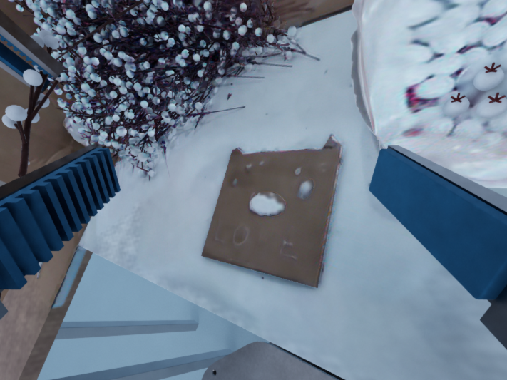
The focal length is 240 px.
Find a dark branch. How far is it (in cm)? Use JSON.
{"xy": [36, 78], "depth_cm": 16.9}
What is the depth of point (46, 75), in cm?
20.5
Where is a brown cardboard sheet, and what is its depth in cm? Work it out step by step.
Position in the image: (259, 237)
Edge pixels: (259, 272), (293, 149)
Size in pixels = √((293 − 259)² + (272 − 149)²) = 128 px
Real size ≈ 14.4 cm
Depth = focal length × real size / size in pixels = 240 × 14.4 / 128 = 27.0 cm
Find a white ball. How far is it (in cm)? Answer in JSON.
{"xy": [485, 108], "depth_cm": 15.6}
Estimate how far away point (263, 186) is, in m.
0.288
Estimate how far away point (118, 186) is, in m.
0.088
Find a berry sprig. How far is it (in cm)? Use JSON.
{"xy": [93, 13], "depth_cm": 36.7}
